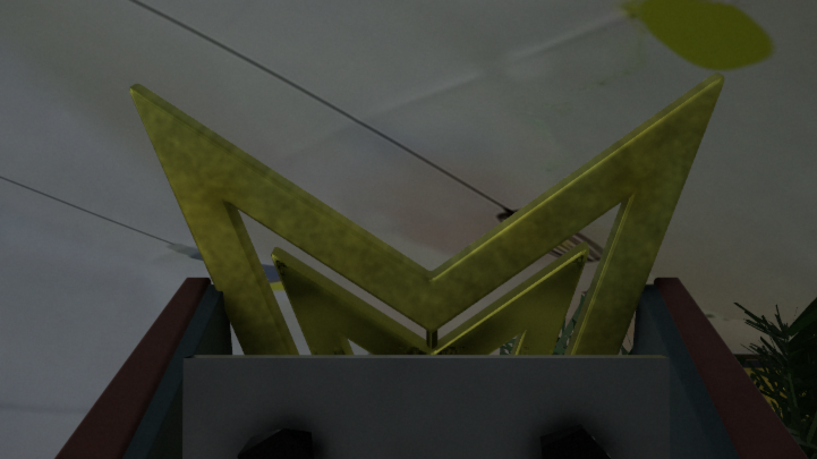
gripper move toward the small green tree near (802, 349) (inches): 5 right / 4 down / 6 forward
